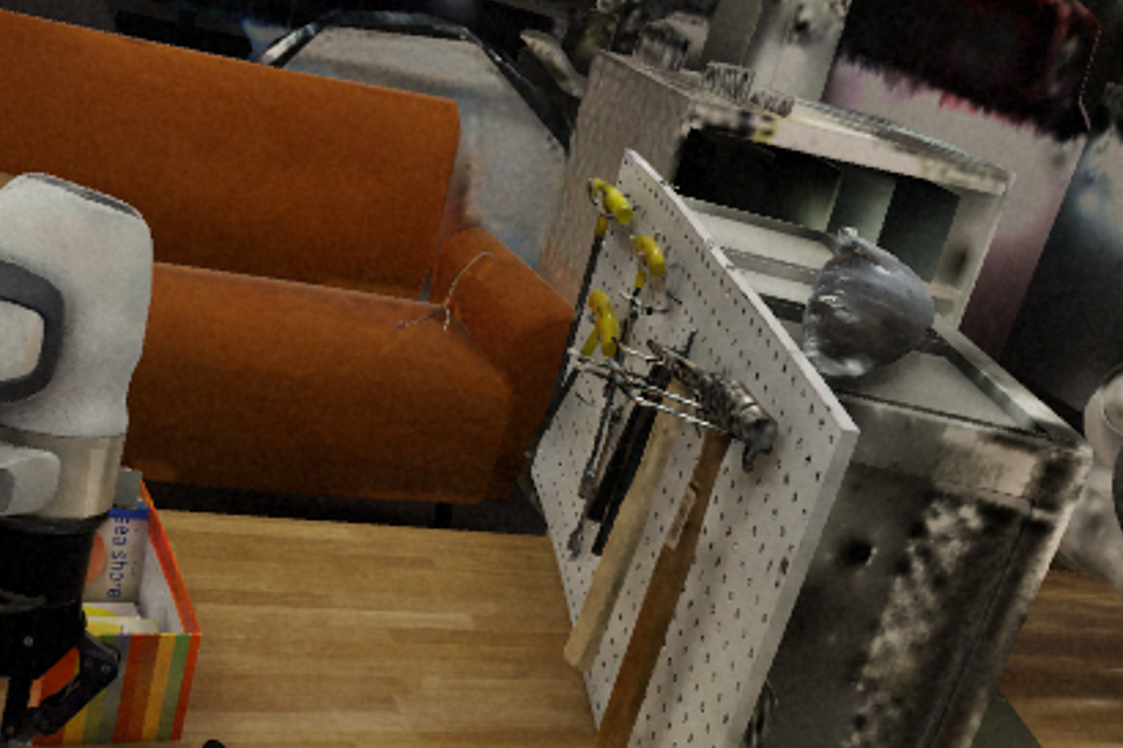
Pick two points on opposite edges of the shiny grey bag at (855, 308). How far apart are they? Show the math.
Real size ≈ 10.2 cm
Edges: (811, 289), (922, 339)
Apparent size = sqrt((922 - 811)^2 + (339 - 289)^2) = 122 px
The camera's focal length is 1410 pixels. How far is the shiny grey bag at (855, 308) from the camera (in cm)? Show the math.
Distance from the camera = focal length * real size / apparent size = 1410 * 10.2 / 122 = 117.9 cm
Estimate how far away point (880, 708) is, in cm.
104.8
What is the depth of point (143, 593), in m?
1.180
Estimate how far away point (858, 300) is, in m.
1.138
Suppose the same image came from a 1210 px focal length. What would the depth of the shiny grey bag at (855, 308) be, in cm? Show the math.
Distance from the camera = focal length * real size / apparent size = 1210 * 10.2 / 122 = 101.2 cm
